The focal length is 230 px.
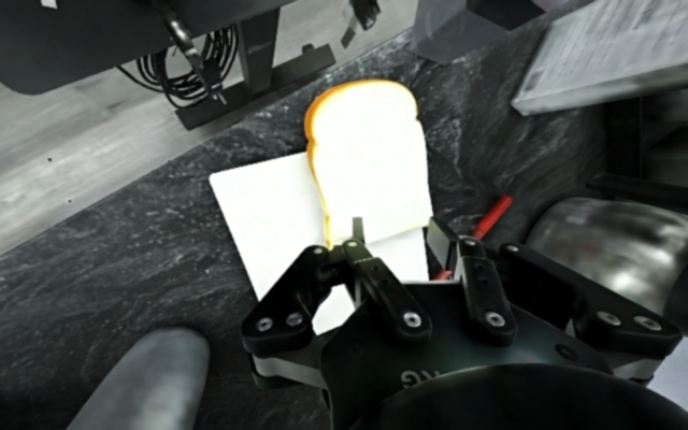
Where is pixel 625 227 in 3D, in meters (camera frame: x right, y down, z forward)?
(0.309, 0.014, 0.248)

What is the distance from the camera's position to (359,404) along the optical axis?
2.17 inches

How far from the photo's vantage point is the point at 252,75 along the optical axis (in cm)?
63.6

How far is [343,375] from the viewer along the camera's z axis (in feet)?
0.202

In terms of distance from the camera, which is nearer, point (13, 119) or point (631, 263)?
point (631, 263)

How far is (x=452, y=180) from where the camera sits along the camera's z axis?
0.265 m

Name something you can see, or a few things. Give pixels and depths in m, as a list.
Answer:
- red marker (484, 223): 0.283 m
- bread slice (370, 169): 0.188 m

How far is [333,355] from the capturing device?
0.067 m

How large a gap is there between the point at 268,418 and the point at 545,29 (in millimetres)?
552

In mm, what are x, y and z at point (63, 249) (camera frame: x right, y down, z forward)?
(-213, 27, 171)

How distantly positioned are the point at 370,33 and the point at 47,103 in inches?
47.78

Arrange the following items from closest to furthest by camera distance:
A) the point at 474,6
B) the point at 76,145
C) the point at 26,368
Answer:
the point at 474,6 < the point at 26,368 < the point at 76,145

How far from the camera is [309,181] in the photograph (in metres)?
0.203

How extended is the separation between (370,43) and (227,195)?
1141 millimetres

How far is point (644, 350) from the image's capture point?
6.8 cm

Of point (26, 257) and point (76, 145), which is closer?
point (26, 257)

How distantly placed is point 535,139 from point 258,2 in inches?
14.97

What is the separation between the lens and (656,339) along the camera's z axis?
0.066 m
